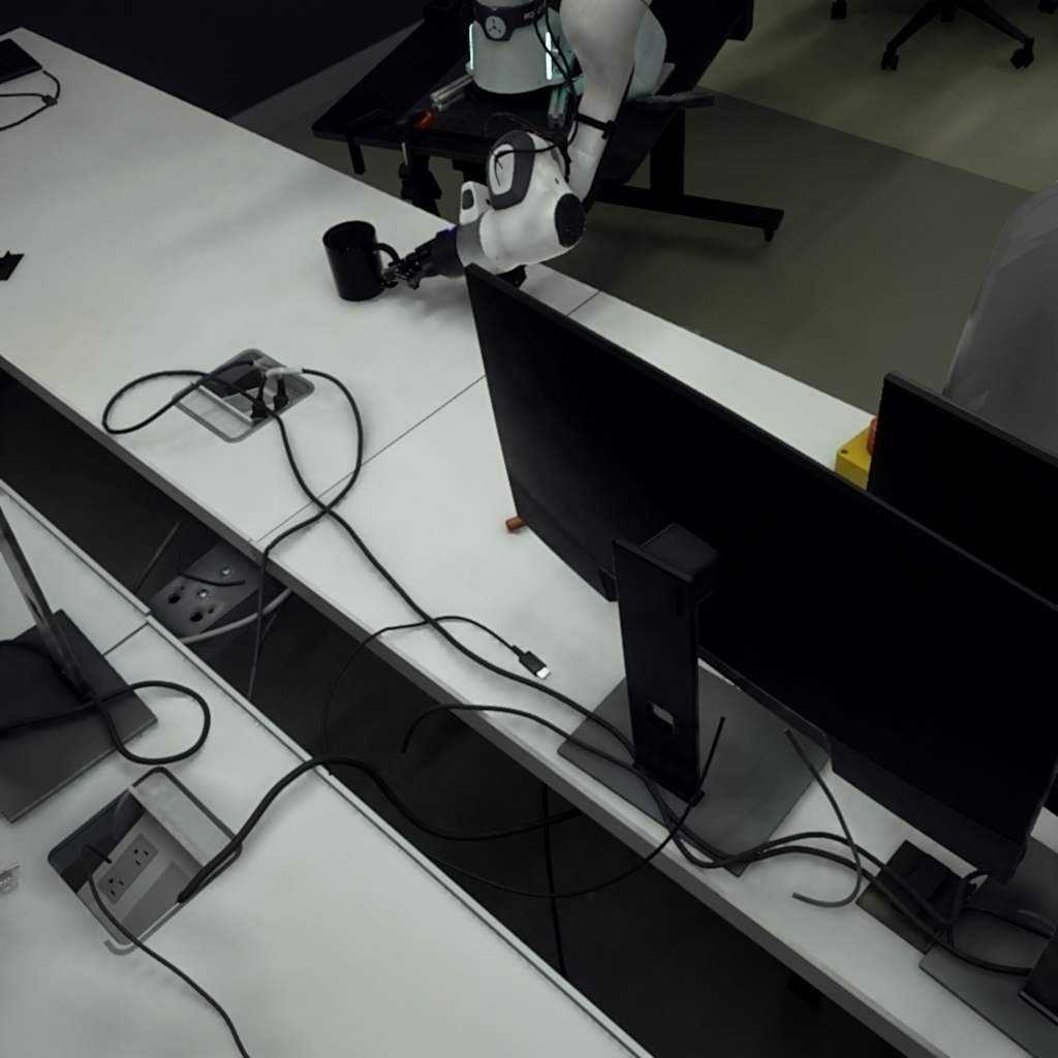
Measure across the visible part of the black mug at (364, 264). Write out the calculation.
Actual size ≈ 12.2 cm
Endpoints: (352, 220), (374, 297)
Size in pixels = √((374 − 352)² + (297 − 220)²) = 80 px
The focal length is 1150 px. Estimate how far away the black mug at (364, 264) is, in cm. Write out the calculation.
Depth = focal length × actual size ÷ size in pixels = 1150 × 12.2 ÷ 80 = 175.4 cm
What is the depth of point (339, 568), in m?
1.427
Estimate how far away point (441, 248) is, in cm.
167.0
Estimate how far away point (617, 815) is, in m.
1.154
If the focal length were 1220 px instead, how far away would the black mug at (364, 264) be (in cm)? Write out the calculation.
Depth = focal length × actual size ÷ size in pixels = 1220 × 12.2 ÷ 80 = 186.1 cm
